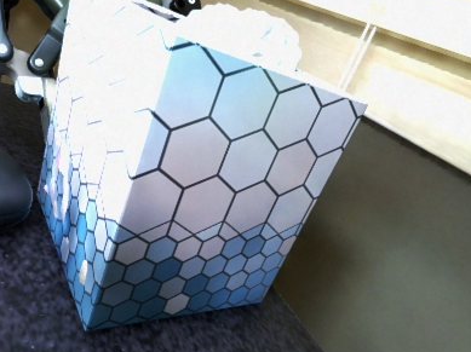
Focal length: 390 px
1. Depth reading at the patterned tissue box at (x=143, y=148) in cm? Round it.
approximately 13 cm
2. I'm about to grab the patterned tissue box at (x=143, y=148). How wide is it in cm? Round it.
approximately 15 cm
